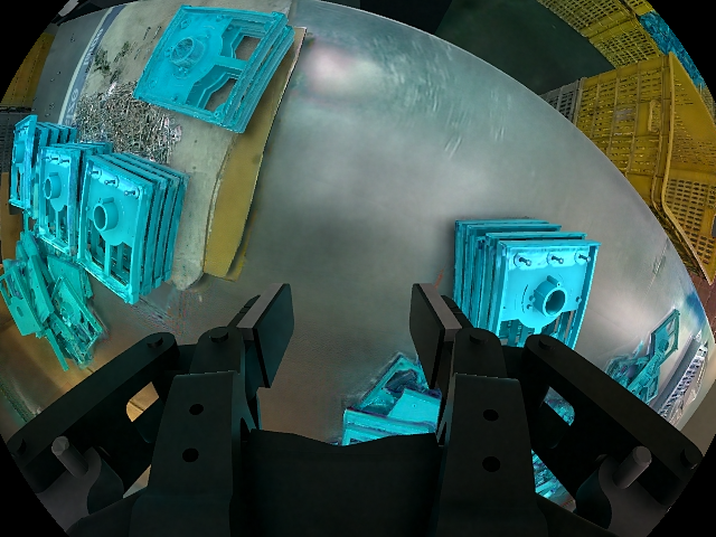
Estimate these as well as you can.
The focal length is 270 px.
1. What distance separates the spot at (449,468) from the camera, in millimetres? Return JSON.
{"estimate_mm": 25}
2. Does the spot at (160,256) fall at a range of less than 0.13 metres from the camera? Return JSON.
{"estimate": false}
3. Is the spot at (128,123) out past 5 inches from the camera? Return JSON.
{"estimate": true}
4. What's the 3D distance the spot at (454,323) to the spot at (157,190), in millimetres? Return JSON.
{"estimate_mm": 230}
